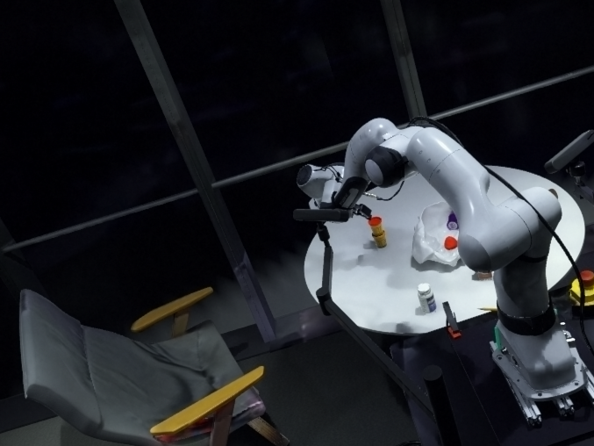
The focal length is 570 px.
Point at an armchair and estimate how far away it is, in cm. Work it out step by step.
Pixel: (136, 391)
Edge pixels: (25, 396), (258, 394)
Size in the image = sqrt((258 - 25)^2 + (396 - 394)^2) = 233 px
Actual size: about 78.5 cm
Depth = focal length * actual size / size in the image = 570 * 78.5 / 233 = 192.0 cm
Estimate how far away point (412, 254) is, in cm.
192.7
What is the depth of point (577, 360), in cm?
125.8
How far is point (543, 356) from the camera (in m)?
1.210
